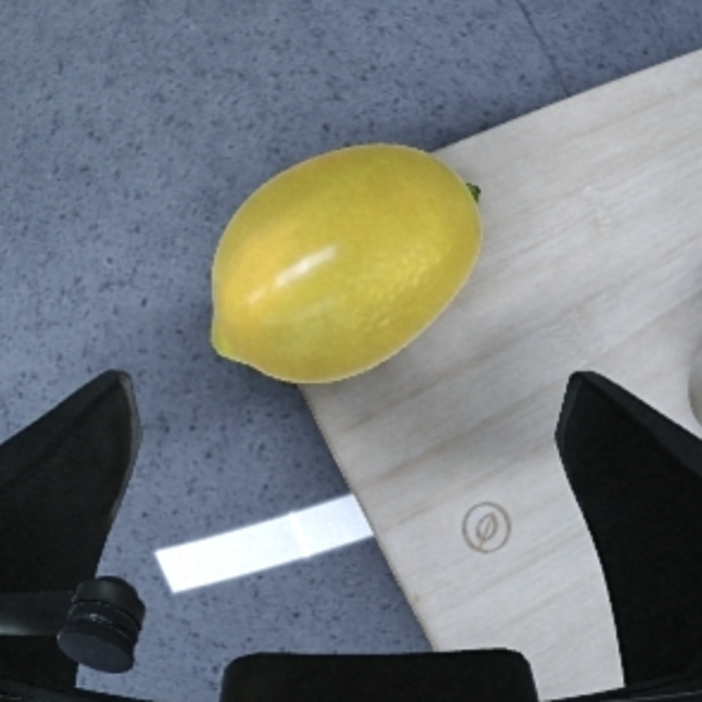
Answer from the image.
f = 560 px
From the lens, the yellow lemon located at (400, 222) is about 0.141 meters away.
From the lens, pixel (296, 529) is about 0.216 meters away.
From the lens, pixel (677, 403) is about 0.200 meters away.
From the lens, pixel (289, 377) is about 0.160 meters away.
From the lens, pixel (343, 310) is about 0.144 meters away.
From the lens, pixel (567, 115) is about 0.204 meters away.
